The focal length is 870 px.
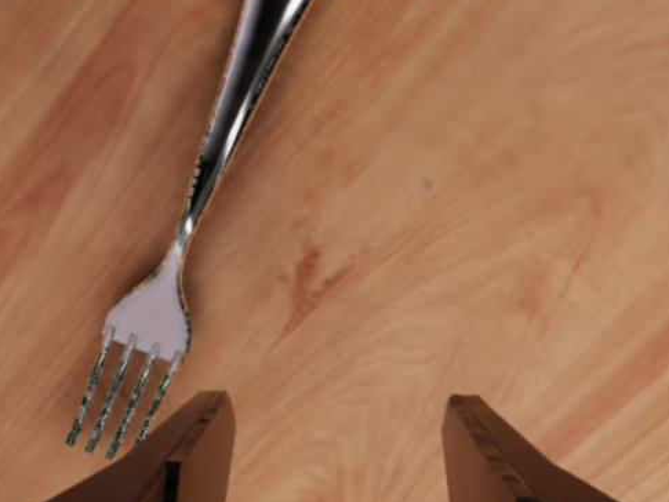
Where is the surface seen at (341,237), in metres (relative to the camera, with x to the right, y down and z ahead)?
(0.002, -0.003, 0.205)

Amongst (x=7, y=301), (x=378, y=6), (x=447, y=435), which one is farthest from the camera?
(x=7, y=301)

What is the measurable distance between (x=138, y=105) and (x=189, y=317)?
0.170ft

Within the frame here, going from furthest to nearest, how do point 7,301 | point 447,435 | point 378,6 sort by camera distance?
point 7,301 > point 378,6 > point 447,435

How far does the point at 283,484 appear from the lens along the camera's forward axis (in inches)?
8.92

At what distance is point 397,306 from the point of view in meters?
0.210

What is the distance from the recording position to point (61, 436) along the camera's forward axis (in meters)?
0.223

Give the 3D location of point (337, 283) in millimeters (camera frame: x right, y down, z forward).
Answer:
(1, 8, 208)

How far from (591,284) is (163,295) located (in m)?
0.101

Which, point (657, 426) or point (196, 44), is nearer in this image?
point (196, 44)

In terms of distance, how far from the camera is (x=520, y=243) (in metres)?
0.204

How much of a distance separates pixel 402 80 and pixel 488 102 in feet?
0.066

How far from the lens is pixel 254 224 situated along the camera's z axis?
8.03 inches

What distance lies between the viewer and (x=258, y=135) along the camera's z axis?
197 millimetres

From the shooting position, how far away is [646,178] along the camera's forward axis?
0.199 metres

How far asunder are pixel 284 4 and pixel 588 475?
0.141 m

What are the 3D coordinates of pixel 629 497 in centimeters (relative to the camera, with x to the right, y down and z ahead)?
(7.9, 6.6, 22.7)

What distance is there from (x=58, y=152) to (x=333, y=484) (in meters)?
0.108

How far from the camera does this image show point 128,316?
0.674 feet

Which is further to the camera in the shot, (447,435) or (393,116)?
(393,116)

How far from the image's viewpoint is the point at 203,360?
0.707 feet

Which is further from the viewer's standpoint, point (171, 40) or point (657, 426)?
point (657, 426)

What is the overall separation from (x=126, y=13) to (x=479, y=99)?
7.9 centimetres
